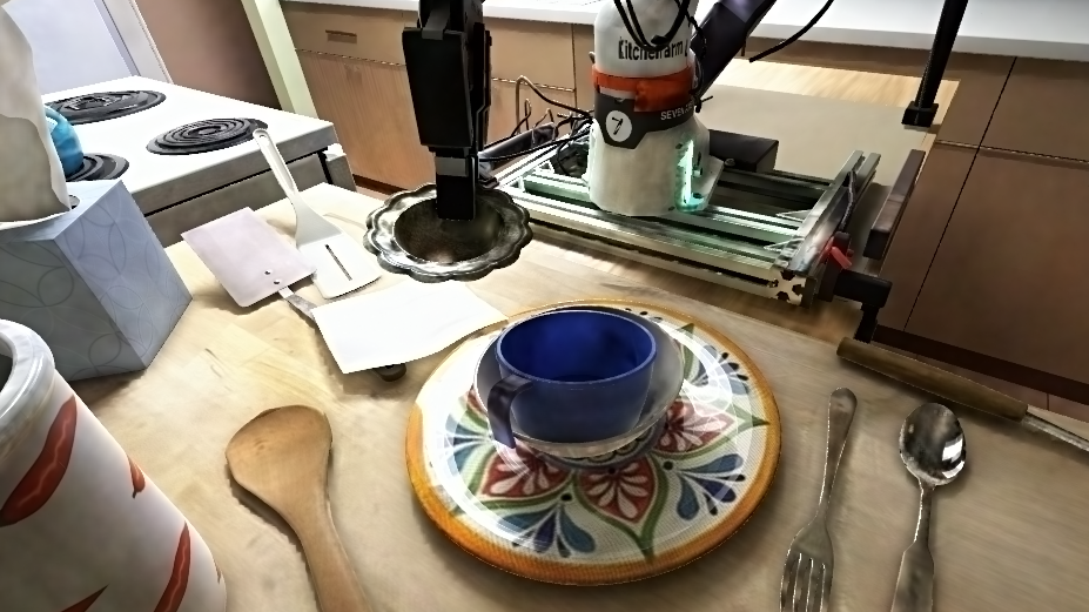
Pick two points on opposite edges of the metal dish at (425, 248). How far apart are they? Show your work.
Actual size ≈ 9.1 cm
Edges: (365, 233), (533, 233)
Apparent size = 533 − 365 = 168 px
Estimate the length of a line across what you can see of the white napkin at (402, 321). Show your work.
Actual size ≈ 14.1 cm
Edges: (327, 345), (480, 298)
Apparent size = √((480 − 327)² + (345 − 298)²) = 160 px
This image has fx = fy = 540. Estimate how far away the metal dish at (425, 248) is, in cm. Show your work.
Distance from the camera = focal length × actual size / apparent size = 540 × 9.1 / 168 = 29.2 cm
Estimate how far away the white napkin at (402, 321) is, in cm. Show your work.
Distance from the camera = focal length × actual size / apparent size = 540 × 14.1 / 160 = 47.6 cm
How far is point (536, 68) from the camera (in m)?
1.986
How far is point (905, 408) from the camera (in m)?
0.412
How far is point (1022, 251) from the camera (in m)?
1.472
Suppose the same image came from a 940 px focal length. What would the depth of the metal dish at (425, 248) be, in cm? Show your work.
Distance from the camera = focal length × actual size / apparent size = 940 × 9.1 / 168 = 50.9 cm
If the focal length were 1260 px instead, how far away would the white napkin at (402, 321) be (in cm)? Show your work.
Distance from the camera = focal length × actual size / apparent size = 1260 × 14.1 / 160 = 111.0 cm
